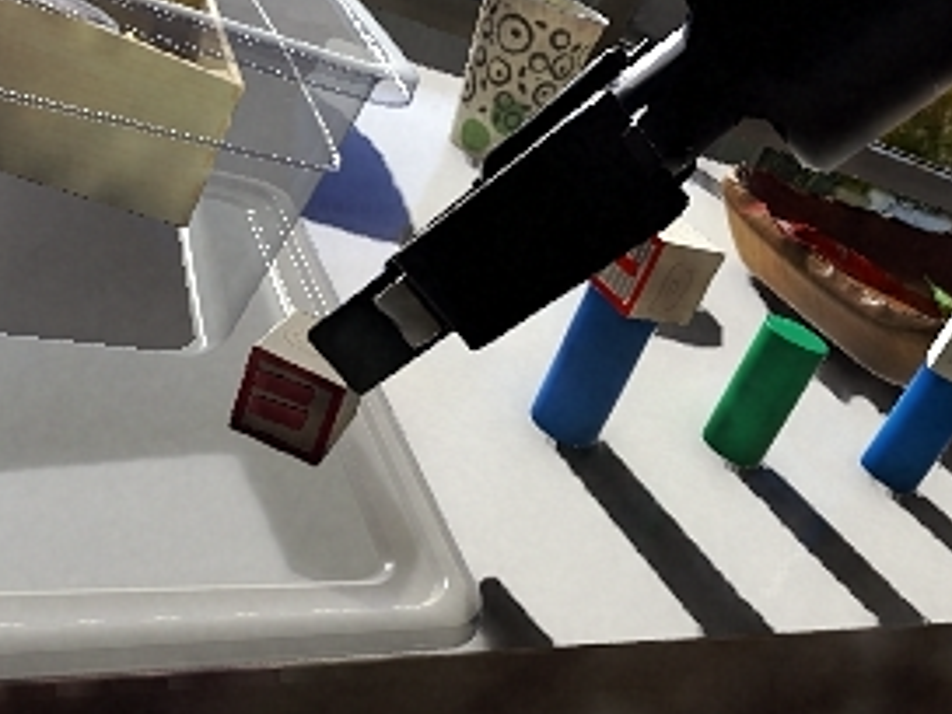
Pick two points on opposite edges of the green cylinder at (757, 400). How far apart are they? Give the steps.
Physical size ≈ 6.5 cm
Edge pixels: (723, 458), (802, 326)
Apparent size = √((802 − 723)² + (458 − 326)²) = 154 px
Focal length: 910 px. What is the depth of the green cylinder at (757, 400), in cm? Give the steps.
Distance = focal length × physical size / apparent size = 910 × 6.5 / 154 = 38.4 cm
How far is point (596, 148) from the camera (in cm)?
16.6
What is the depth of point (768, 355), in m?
0.373
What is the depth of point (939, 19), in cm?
18.3
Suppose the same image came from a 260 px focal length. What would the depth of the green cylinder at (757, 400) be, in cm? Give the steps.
Distance = focal length × physical size / apparent size = 260 × 6.5 / 154 = 11.0 cm
